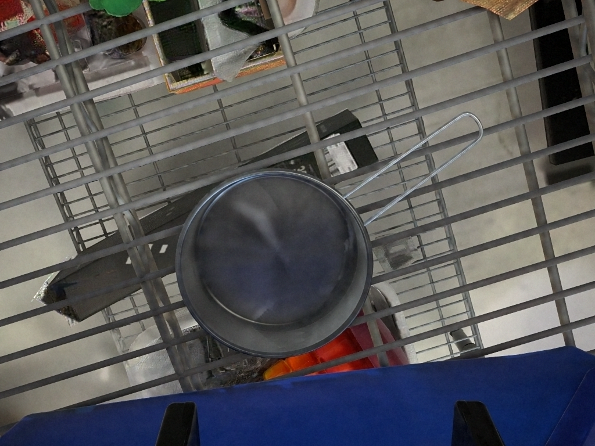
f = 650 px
1. Let me check the distance from point x=316, y=329 to the silver pan near x=295, y=261. (Unit: cm)
About 3.8 cm.
2. From the camera, how far is point x=556, y=353? (Unit: cm)
About 35.0 cm.
3. Need the farther of point x=560, y=443 and point x=594, y=128 from the camera.
Point x=594, y=128.
4. Let me know the depth of the silver pan near x=295, y=261. (Unit: cm)
About 35.0 cm.
5. How far is point x=413, y=255 from where the picture was taken? (Unit: cm)
About 95.5 cm.
6. So how far away from us is point x=316, y=329 in this picture? (Unit: cm)
About 34.6 cm.
